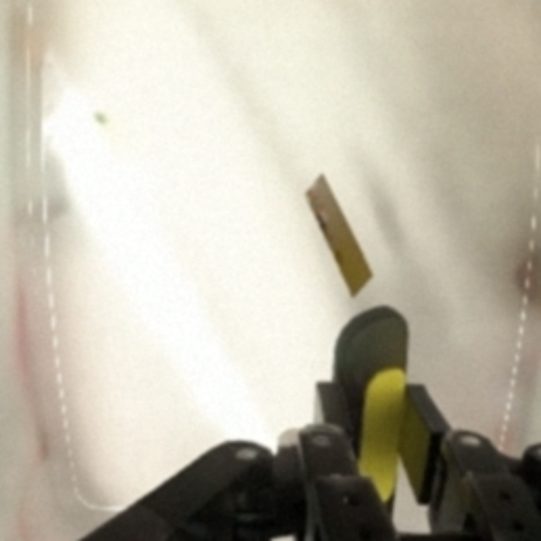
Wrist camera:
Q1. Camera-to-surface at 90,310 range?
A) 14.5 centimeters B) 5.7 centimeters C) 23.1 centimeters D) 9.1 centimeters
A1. C) 23.1 centimeters

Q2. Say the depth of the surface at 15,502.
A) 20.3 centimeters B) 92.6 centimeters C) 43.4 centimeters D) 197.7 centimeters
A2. A) 20.3 centimeters

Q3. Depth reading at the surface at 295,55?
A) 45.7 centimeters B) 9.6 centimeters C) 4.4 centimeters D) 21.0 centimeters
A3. D) 21.0 centimeters

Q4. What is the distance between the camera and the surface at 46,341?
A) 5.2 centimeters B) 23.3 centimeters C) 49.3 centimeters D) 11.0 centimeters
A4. B) 23.3 centimeters

